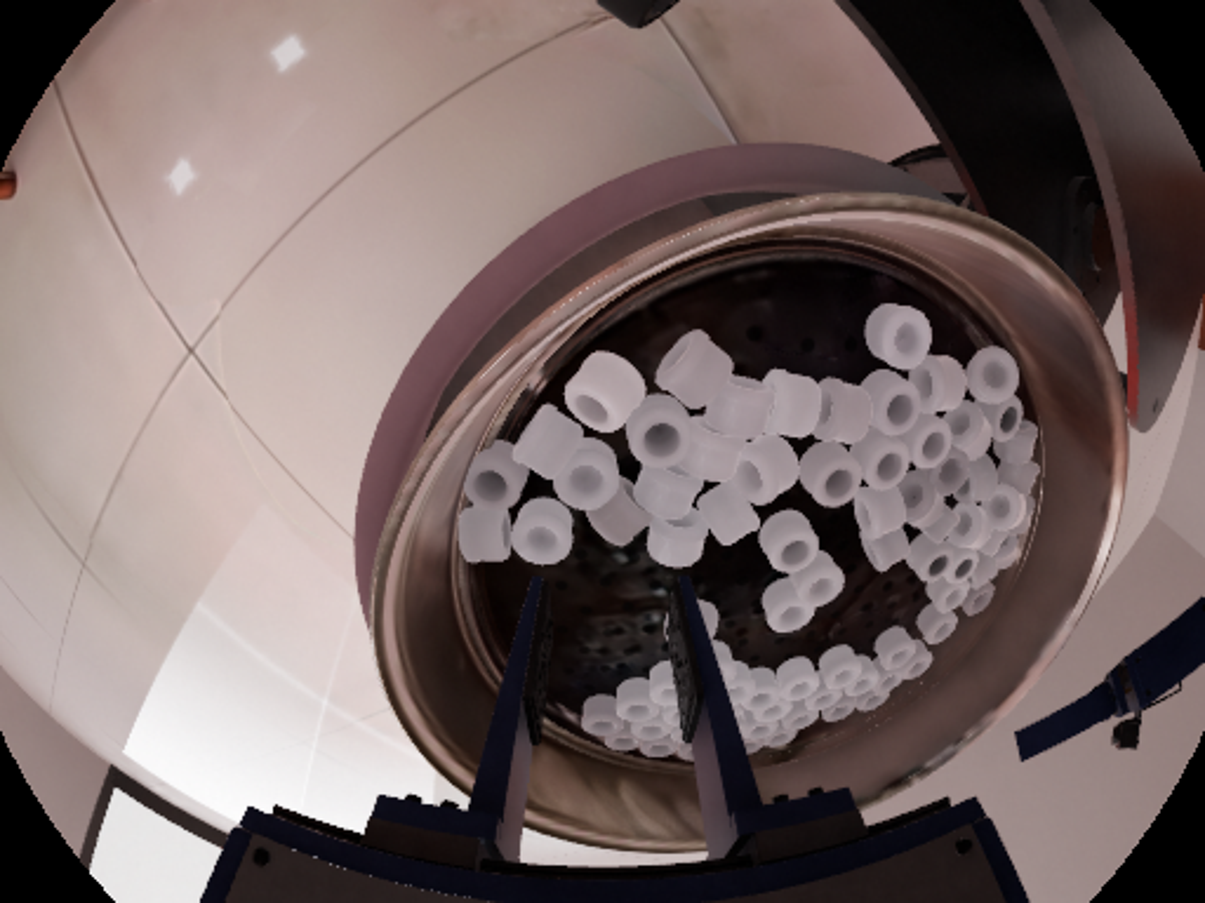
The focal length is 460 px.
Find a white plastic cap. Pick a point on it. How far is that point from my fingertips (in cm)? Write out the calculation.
Where the fingertips would meet: at (610, 607), depth ~ 15.5 cm
White plastic cap: at (537, 534), depth ~ 17.6 cm
Forward = object depth - fingertip depth = 17.6 - 15.5 = 2.1 cm
Right of the fingertips ~ -2.8 cm
Down from the fingertips ~ -2.2 cm
Distance = sqrt(forward**2 + right**2 + down**2) = sqrt(2.1**2 + (-2.8)**2 + (-2.2)**2) = 4.1 cm
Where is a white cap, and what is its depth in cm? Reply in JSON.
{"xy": [843, 410], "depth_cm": 14.5}
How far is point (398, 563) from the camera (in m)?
0.114
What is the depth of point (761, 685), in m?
0.217
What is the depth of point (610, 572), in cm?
20.0
